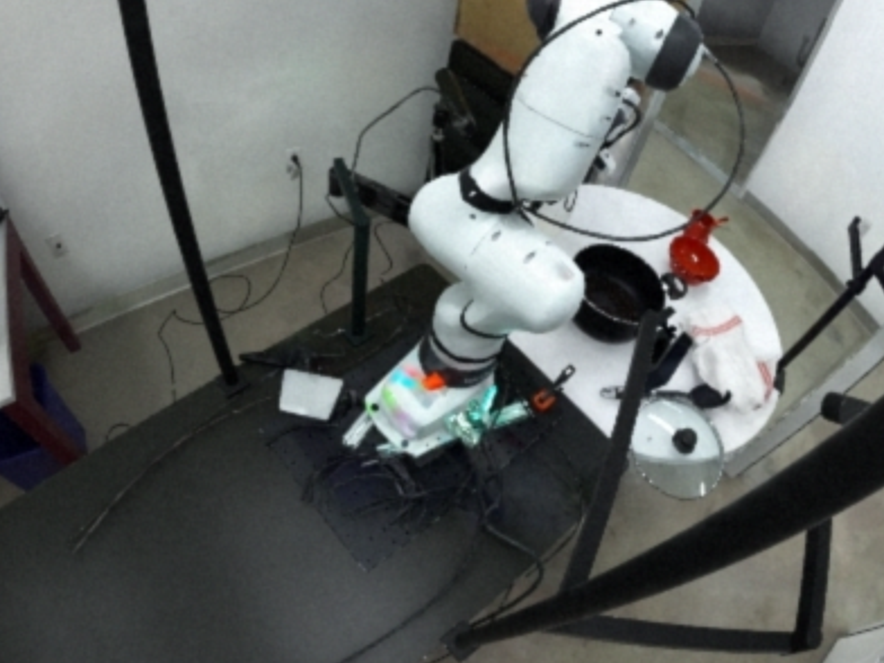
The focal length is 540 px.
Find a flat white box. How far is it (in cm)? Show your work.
Position in the image: (323, 391)
Edge pixels: (282, 391), (338, 402)
Span in the image = sqrt((338 - 282)^2 + (402 - 391)^2) = 57 px
Real span: about 9.9 cm
Depth = focal length * real span / span in the image = 540 * 9.9 / 57 = 93.8 cm
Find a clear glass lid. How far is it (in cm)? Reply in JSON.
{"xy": [686, 445], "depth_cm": 98.3}
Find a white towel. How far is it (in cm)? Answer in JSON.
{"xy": [725, 370], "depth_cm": 110.5}
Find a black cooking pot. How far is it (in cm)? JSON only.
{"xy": [607, 258], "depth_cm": 126.8}
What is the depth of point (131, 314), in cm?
201.1
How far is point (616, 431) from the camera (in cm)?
44.6
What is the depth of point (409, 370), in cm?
83.3
